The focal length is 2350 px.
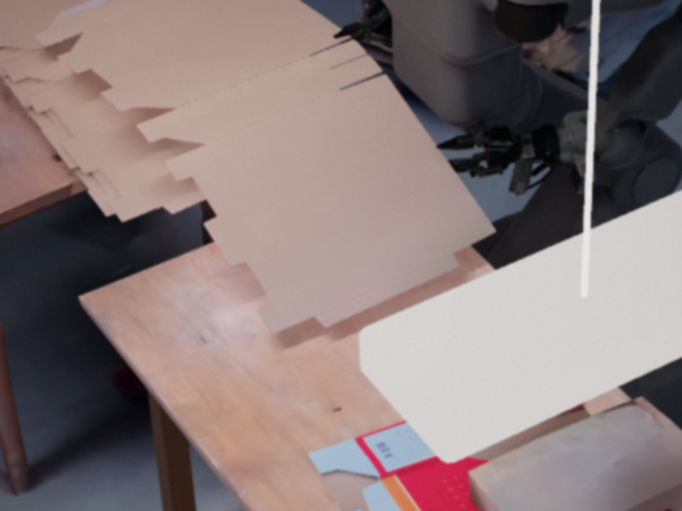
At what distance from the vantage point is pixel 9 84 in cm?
410.8

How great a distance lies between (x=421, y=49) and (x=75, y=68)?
1.974ft

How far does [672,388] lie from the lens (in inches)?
167.46

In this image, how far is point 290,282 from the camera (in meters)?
3.65

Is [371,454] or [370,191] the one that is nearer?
[371,454]

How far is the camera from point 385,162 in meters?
3.79

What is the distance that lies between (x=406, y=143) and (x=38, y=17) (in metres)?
0.81

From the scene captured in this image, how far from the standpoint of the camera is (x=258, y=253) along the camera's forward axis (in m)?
3.67

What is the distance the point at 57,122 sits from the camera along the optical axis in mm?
4041

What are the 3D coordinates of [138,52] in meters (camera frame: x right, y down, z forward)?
(-0.344, -0.345, 3.996)

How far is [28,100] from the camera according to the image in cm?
407.1

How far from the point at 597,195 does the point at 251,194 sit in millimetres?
761

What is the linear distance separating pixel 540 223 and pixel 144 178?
2.506 ft

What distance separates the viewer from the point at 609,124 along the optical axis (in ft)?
12.51

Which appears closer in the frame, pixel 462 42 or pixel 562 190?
pixel 462 42

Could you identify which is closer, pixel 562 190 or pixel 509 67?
pixel 509 67

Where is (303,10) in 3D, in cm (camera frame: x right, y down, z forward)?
(-6.5, -42.1, 404.5)
